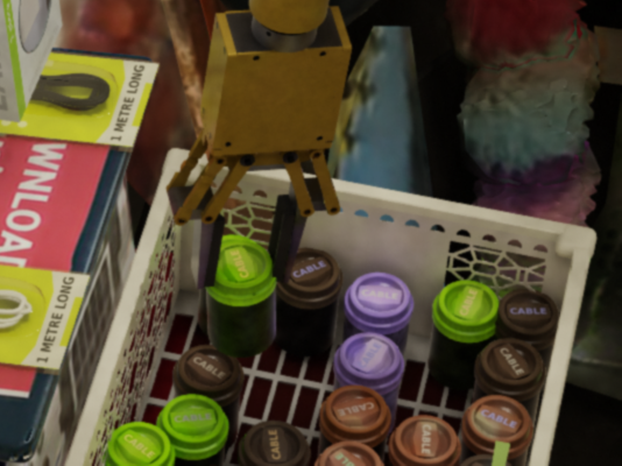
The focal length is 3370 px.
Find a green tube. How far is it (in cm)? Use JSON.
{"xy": [253, 303], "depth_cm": 232.0}
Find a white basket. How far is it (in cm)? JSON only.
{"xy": [374, 239], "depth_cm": 248.4}
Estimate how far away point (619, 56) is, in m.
3.256
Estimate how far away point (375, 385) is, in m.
2.424
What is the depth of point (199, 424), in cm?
238.5
